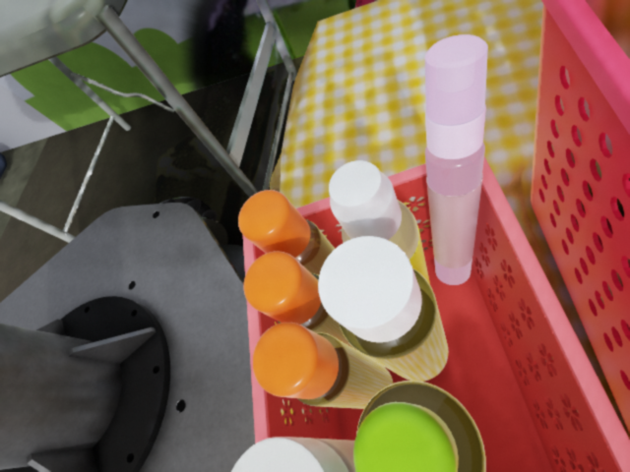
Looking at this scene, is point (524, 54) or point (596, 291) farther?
point (524, 54)

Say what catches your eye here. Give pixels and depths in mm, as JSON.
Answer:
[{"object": "furniture", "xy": [55, 20], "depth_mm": 385}]

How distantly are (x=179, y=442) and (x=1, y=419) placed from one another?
15.4 cm

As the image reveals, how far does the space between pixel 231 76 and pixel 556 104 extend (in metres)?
1.15

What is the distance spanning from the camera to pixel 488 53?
28.8 cm

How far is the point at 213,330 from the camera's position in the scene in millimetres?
413

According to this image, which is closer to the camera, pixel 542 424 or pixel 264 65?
pixel 542 424

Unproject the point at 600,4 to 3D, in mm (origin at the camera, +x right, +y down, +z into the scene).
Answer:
(79, -64, 99)

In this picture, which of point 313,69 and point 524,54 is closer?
point 524,54

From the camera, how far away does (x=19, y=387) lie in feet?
1.04

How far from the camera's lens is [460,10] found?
31.9 centimetres

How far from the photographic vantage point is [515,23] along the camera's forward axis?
0.29 meters

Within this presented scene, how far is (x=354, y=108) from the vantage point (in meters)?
0.31

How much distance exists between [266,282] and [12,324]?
62.6 cm

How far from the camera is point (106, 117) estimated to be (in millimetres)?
1313

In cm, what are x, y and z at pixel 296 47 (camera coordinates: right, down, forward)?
(-5.3, -54.7, 103.9)

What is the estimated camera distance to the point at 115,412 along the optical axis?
40.1cm

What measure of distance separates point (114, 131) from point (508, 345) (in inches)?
55.47
